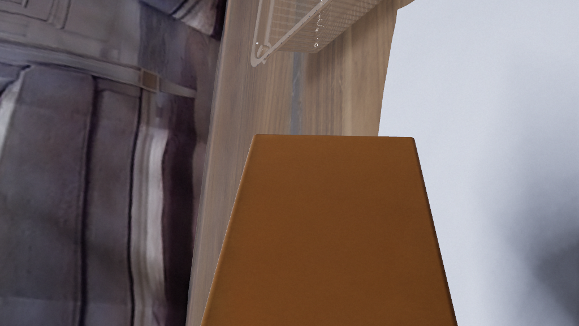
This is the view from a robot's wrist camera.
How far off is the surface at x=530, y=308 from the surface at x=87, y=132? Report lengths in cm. Around 59.9cm
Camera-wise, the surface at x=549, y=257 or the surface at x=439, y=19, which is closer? The surface at x=549, y=257
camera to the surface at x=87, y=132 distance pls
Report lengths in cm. Around 72.6cm
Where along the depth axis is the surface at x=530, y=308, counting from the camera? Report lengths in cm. Around 21.8cm
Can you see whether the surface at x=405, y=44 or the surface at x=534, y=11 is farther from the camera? The surface at x=405, y=44
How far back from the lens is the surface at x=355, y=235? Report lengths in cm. Around 11.7cm
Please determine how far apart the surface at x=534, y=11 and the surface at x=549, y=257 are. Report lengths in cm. Around 9.6cm
